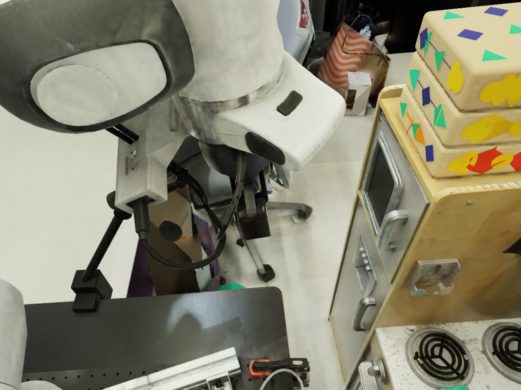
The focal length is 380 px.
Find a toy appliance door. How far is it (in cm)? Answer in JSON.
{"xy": [393, 214], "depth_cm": 64.6}
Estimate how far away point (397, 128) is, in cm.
66.4
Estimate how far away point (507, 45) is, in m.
0.47
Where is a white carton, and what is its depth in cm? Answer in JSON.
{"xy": [352, 99], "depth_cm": 222.0}
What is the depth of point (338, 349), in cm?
135.0
